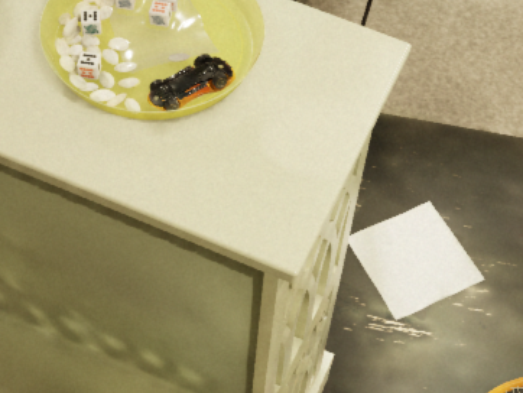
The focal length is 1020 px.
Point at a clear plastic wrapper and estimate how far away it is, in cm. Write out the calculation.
Pixel: (153, 20)
Endpoints: (112, 27), (194, 8)
Span in pixels = √((194 - 112)² + (27 - 8)²) = 84 px
Actual span ≈ 7.1 cm
Distance = focal length × actual span / span in pixels = 1020 × 7.1 / 84 = 86.2 cm
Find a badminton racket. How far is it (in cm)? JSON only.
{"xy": [509, 385], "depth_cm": 151.1}
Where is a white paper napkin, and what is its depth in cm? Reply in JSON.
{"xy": [419, 249], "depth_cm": 164.6}
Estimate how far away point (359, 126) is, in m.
0.841
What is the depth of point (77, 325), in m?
1.007
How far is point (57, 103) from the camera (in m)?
0.818
